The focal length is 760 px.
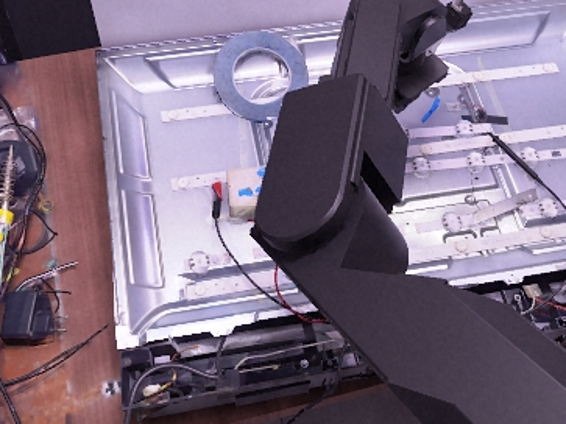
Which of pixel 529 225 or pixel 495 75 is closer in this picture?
pixel 529 225

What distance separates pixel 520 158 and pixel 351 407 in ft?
2.68

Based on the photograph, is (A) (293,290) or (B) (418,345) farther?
(A) (293,290)

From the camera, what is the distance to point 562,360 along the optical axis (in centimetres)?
44.5

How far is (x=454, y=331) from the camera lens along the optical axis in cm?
47.6

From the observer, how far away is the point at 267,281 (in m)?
0.92

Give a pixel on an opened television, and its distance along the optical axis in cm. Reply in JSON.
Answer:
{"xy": [529, 39], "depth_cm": 111.4}

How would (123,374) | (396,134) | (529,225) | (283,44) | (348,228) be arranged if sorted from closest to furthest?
(348,228)
(396,134)
(123,374)
(529,225)
(283,44)

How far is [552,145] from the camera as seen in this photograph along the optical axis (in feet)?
3.38

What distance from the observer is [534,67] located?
1.09m

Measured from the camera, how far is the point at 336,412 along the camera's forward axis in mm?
1635

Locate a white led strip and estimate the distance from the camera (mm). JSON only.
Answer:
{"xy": [501, 242], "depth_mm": 954}

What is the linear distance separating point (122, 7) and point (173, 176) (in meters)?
0.23

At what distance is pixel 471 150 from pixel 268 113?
0.906 feet

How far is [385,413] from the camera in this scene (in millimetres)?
1635

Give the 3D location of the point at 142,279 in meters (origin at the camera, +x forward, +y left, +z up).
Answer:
(0.894, 0.164, -0.079)

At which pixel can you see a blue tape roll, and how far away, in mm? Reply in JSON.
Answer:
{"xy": [222, 70], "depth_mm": 1033}

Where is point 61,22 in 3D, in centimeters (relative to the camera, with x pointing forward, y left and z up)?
(122.5, 35.9, 30.7)

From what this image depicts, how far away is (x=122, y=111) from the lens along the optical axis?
1.00 meters

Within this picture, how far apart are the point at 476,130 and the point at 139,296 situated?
497 mm
